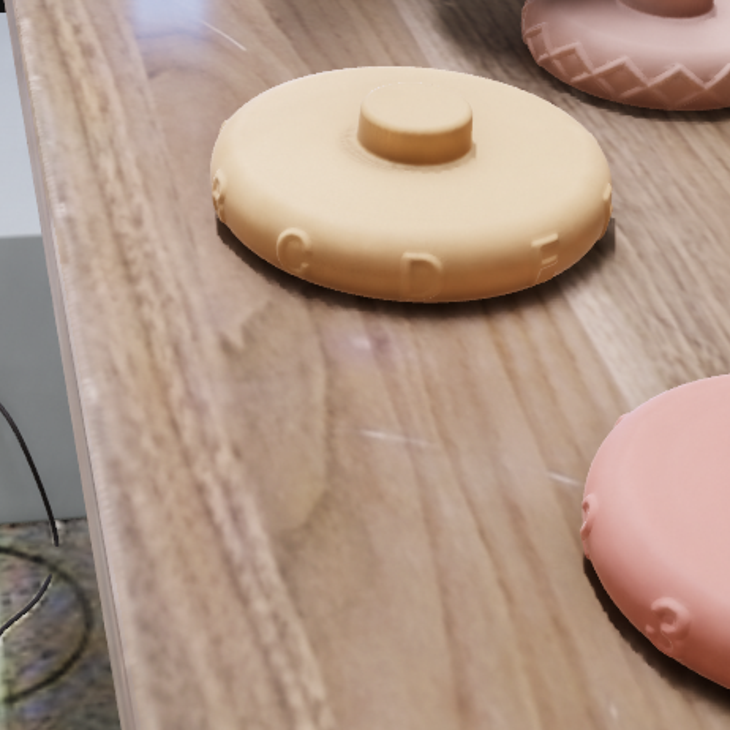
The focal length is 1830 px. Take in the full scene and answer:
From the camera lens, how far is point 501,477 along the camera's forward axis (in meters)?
0.348

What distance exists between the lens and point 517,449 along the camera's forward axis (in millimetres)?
356

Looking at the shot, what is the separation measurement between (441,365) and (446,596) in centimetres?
7.3

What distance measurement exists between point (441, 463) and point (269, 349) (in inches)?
1.99

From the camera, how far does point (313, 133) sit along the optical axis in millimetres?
423

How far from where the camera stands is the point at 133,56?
0.495m

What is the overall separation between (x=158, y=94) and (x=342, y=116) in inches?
2.66

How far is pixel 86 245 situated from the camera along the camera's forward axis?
411 mm

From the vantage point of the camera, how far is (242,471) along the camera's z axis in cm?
34.5

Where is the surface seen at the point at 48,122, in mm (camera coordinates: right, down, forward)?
(-80, -61, 460)

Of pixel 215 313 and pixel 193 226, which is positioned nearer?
pixel 215 313

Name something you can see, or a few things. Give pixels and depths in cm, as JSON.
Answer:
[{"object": "pink ring", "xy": [686, 48], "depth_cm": 47.9}]

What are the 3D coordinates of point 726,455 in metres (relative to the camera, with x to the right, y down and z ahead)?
(0.065, 0.016, 0.327)

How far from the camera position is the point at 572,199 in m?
0.406

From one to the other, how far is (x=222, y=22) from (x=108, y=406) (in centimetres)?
18.9

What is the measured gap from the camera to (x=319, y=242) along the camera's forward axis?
392mm
